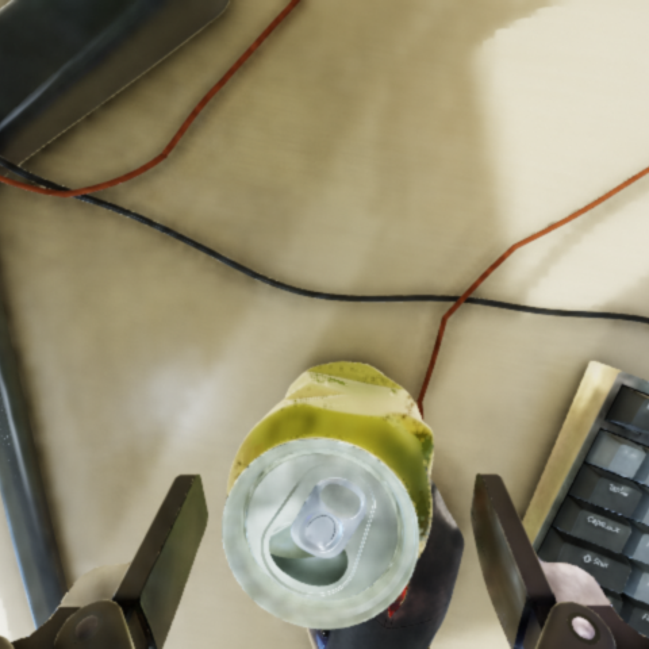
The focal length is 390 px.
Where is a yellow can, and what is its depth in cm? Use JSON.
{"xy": [326, 525], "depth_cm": 10.6}
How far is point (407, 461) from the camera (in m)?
0.11
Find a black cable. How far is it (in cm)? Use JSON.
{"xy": [85, 199], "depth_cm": 19.5}
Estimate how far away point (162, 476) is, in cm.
22.1
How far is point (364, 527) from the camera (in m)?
0.11
